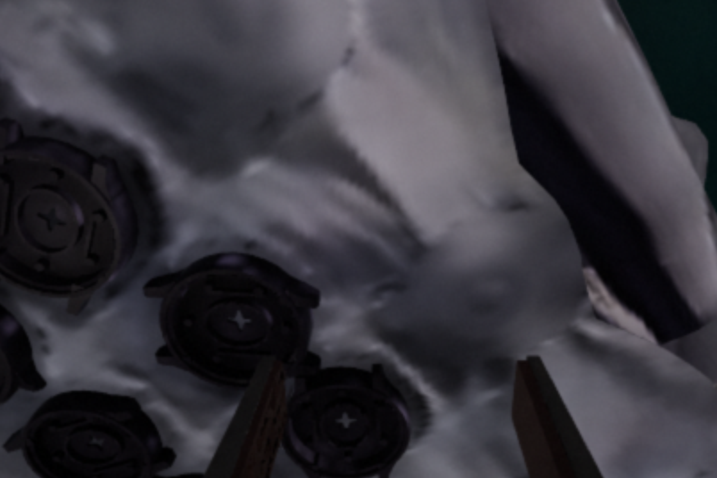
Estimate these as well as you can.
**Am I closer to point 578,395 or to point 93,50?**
point 578,395

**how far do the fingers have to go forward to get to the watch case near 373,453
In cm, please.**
3.9

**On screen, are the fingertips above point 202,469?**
yes

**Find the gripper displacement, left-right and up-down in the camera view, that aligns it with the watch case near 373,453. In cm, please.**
left by 1.0, then down by 5.7

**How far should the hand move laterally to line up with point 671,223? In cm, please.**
right by 8.9

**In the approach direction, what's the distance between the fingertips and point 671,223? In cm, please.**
4.3

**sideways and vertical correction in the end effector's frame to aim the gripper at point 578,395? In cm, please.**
right by 6.5, then down by 2.9

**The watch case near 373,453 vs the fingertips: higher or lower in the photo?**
lower

